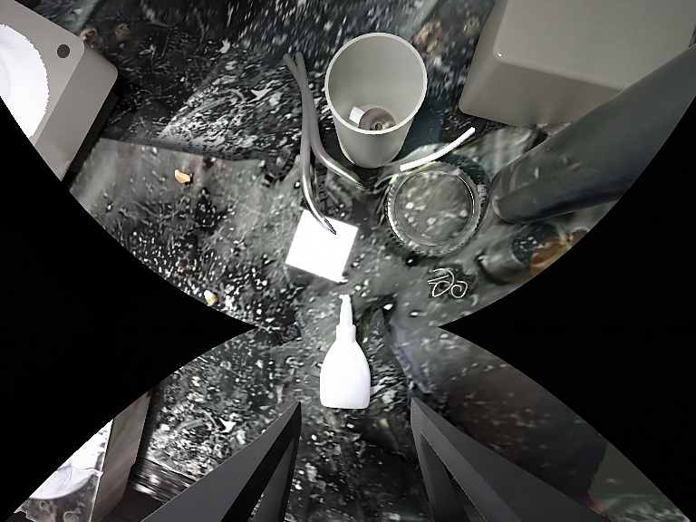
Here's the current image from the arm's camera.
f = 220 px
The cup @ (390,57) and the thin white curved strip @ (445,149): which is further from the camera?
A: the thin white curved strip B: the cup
A
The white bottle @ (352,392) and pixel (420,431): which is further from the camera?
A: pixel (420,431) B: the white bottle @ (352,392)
B
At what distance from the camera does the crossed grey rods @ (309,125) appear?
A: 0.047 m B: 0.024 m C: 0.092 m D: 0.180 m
D
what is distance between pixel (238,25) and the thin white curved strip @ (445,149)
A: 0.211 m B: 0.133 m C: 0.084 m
A
